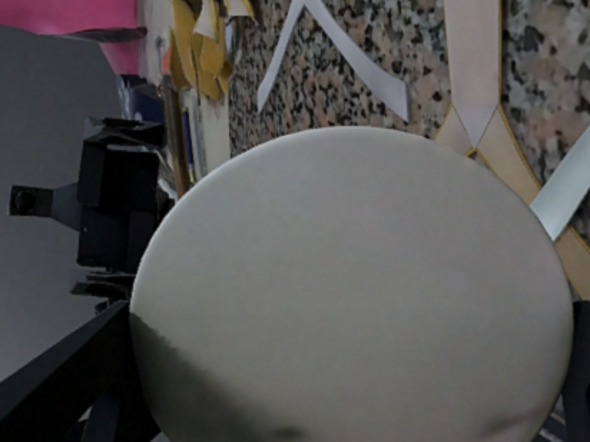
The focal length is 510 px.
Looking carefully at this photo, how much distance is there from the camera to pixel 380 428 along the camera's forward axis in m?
0.086

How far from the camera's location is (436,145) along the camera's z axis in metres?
0.074

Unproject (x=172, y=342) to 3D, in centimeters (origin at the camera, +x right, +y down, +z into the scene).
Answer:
(-2.2, 2.1, 8.6)

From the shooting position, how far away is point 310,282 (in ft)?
0.265

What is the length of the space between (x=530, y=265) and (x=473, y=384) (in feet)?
0.077

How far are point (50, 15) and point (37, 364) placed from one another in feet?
3.244

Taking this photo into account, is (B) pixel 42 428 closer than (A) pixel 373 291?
Yes

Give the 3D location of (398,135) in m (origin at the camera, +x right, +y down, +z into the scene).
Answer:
(0.015, -0.013, 0.074)

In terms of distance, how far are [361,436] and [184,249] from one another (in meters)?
0.046

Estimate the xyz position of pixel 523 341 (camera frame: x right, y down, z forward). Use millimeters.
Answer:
(39, 20, 79)

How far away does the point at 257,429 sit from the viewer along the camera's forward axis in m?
0.089

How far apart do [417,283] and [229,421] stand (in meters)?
0.043

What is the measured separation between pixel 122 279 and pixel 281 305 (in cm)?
30.7

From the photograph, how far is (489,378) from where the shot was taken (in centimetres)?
8.2

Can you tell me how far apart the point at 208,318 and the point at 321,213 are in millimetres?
26

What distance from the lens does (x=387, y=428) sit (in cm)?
8.6

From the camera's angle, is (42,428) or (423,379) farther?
(423,379)

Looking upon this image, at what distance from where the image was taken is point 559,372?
8.0cm

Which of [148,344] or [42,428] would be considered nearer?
[42,428]

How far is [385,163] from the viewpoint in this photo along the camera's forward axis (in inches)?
2.95

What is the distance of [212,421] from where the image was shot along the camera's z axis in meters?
0.089
